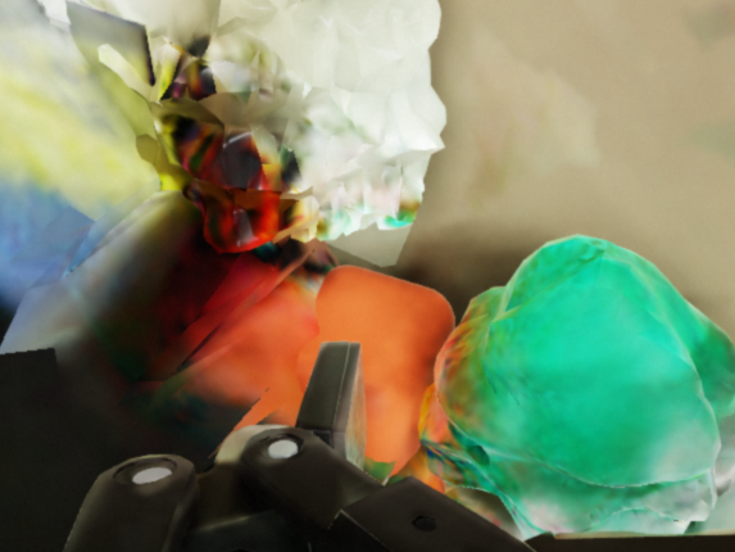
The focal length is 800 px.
Is point 304,10 on the gripper's line, within 5 centimetres?
(A) Yes (B) No
Answer: (B)
Measured only along the gripper's pointing direction, how far away from the fingertips is point 304,10?
Answer: 0.5 centimetres
